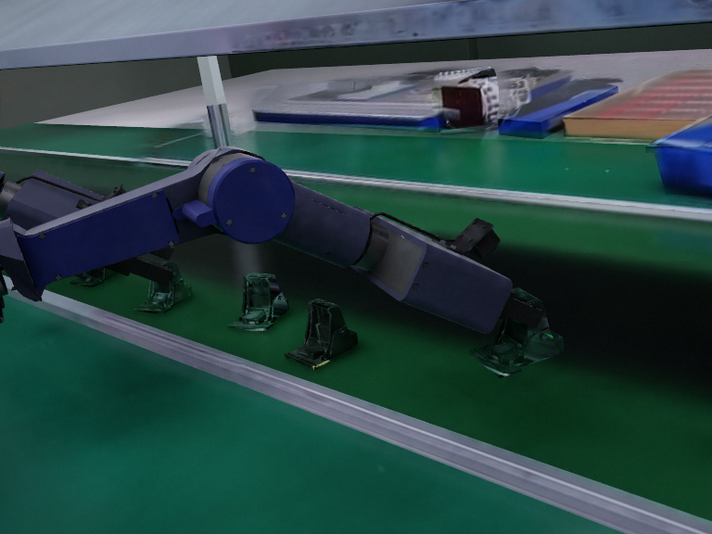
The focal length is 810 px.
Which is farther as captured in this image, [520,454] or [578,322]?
[578,322]

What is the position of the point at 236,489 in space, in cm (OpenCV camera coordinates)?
(-9.9, 18.5, 67.6)

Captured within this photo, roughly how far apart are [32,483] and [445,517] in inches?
14.90

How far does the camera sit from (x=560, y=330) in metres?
0.88

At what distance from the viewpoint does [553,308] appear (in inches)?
36.74

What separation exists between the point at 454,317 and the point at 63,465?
402mm

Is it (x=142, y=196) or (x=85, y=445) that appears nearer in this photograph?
(x=142, y=196)

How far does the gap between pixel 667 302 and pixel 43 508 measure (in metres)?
0.67

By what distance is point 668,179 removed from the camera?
50.13 inches

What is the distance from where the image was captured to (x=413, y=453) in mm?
690

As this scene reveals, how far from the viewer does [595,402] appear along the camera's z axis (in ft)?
2.38

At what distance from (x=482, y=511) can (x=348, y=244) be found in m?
0.22

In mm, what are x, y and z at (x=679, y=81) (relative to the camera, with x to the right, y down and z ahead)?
(809, -466, 2032)

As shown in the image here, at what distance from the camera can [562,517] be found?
0.58 metres

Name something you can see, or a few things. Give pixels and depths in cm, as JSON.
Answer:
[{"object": "long blue tray", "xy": [336, 109], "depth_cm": 241.1}, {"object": "dark green l-shaped component", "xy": [270, 300], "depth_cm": 100.4}]

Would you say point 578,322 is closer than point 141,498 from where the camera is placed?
No

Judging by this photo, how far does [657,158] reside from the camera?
1.27 meters

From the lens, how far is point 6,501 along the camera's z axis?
2.321 ft
